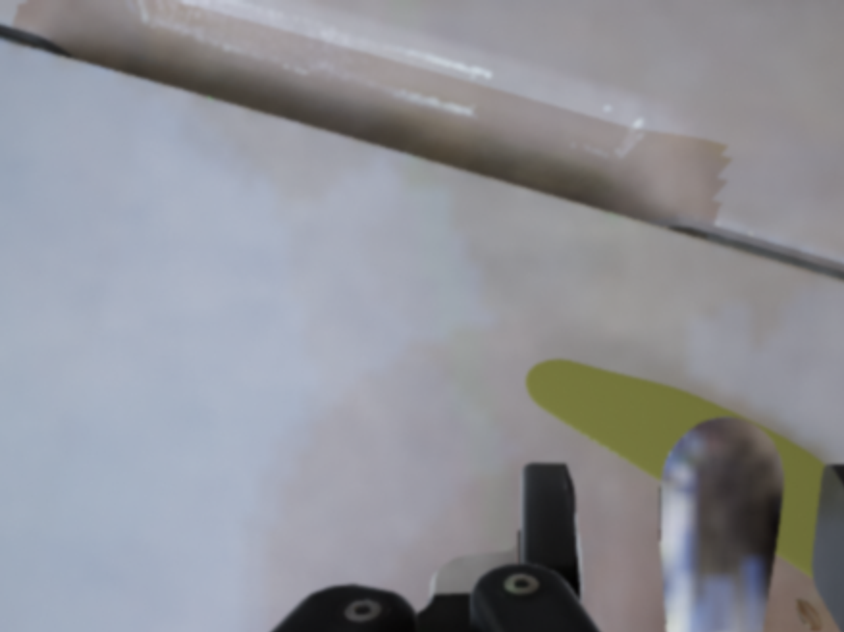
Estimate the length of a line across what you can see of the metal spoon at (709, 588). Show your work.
Actual size ~ 1.6 cm
Opposite edges: (663, 582), (768, 596)
Size in the image = sqrt((768 - 663)**2 + (596 - 582)**2) = 106 px
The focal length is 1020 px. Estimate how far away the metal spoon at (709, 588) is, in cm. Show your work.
Distance from the camera = focal length * actual size / size in the image = 1020 * 1.6 / 106 = 15.4 cm
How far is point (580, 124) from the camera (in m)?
0.26
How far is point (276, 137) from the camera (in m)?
0.24
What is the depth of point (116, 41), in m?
0.26
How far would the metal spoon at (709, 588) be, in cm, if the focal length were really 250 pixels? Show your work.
Distance from the camera = focal length * actual size / size in the image = 250 * 1.6 / 106 = 3.8 cm
